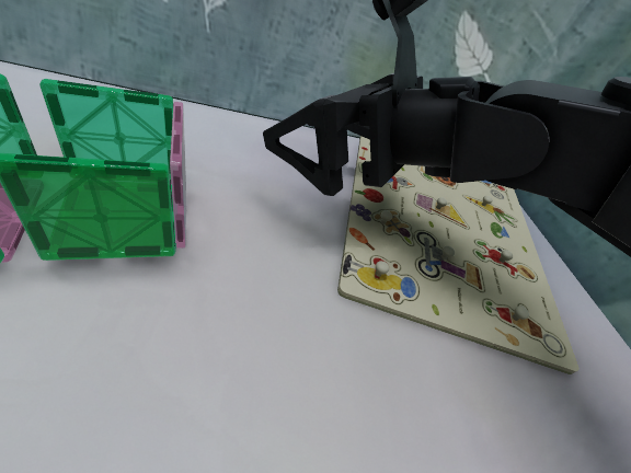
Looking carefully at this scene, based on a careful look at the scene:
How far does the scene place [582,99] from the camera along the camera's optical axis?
0.596 feet

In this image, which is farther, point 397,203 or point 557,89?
point 397,203

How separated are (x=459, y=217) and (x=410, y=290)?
141 mm

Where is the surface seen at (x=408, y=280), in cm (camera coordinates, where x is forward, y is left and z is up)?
(27.0, -7.9, -3.7)

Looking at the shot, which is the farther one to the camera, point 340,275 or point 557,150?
point 340,275

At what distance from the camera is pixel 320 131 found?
21.8cm

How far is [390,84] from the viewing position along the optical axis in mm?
238

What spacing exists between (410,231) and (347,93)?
0.488ft

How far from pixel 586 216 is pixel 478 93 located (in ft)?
0.377

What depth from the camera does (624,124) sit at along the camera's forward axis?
0.165 m

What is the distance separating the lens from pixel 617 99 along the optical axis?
17.2cm

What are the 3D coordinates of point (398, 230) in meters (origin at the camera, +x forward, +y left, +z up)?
(0.313, -0.082, 0.006)

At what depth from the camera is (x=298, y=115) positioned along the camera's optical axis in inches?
9.07

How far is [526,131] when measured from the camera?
184mm

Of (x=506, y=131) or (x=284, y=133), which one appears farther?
(x=284, y=133)

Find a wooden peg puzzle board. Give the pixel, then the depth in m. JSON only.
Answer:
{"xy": [460, 315], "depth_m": 0.258}

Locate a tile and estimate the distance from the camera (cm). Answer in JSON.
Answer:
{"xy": [45, 192], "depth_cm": 17.7}

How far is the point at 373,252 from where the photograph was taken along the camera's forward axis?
284 millimetres

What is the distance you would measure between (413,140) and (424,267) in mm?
114
